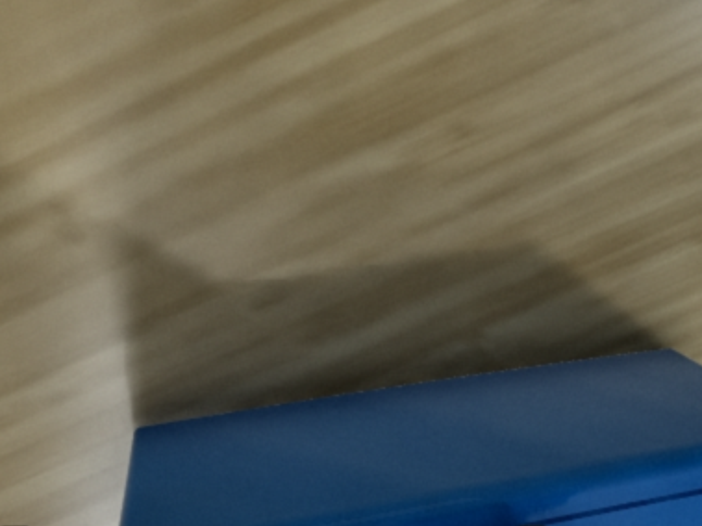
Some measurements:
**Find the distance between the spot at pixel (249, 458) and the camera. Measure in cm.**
Roughly 13.6 centimeters

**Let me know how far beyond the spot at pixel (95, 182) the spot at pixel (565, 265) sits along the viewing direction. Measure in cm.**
Roughly 2.9 centimeters

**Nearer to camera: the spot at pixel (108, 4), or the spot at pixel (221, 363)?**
The spot at pixel (108, 4)

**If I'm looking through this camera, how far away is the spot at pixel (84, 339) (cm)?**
Roughly 13.8 centimeters

